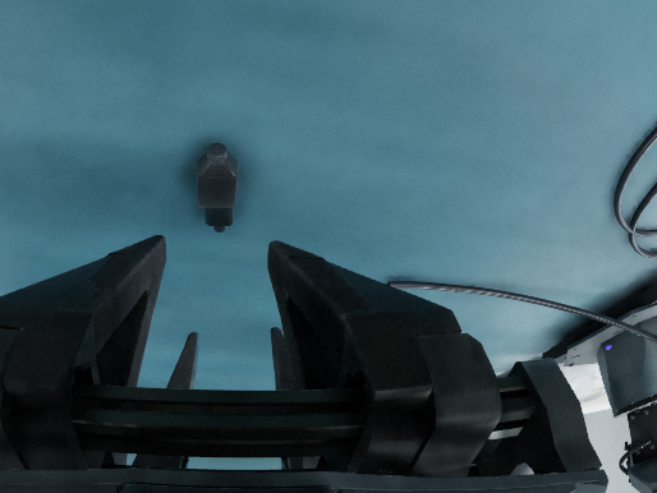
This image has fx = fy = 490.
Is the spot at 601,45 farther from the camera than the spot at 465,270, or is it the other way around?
the spot at 465,270
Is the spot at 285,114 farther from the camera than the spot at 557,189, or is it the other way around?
the spot at 557,189
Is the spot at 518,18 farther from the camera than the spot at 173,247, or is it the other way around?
the spot at 173,247
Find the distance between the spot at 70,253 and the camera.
about 0.254 m
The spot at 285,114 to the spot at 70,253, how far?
about 0.160 m
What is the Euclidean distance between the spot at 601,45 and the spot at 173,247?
about 0.236 m
